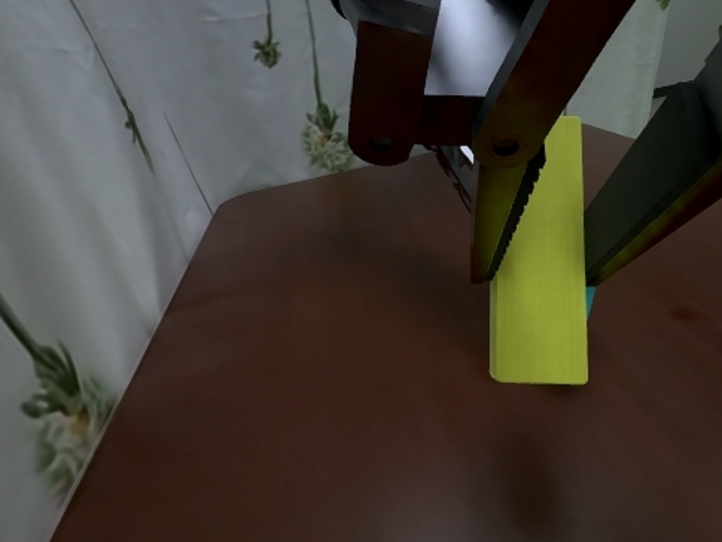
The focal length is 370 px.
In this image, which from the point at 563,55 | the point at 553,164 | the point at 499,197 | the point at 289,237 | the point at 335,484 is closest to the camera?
the point at 563,55

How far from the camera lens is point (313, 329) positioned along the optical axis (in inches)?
11.70

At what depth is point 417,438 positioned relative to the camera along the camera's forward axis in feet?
0.638

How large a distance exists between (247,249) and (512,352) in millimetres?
383

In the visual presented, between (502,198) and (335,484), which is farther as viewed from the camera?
(335,484)

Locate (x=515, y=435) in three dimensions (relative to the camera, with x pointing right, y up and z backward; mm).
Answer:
(81, -86, -178)

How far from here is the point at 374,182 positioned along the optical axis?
1.798ft

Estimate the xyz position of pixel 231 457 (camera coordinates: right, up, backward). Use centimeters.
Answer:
(-6.7, -10.4, -22.0)

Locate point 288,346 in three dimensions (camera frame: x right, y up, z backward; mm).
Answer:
(-49, -56, -289)

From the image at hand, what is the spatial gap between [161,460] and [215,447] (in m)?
0.030

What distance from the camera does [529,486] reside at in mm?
157

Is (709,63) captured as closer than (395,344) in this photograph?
Yes

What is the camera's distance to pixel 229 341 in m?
0.312

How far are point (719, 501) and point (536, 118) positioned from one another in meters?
0.189

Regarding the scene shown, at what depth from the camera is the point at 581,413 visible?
6.94 inches

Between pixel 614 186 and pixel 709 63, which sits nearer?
pixel 709 63

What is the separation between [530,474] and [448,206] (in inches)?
12.52

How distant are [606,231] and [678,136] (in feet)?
0.109

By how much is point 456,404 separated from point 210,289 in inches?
10.74

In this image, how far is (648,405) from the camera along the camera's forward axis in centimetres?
16.8

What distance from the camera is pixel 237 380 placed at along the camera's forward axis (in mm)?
272

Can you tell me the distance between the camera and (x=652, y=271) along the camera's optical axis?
248 mm

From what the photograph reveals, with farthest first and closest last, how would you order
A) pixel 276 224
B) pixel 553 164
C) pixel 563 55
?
pixel 276 224, pixel 553 164, pixel 563 55
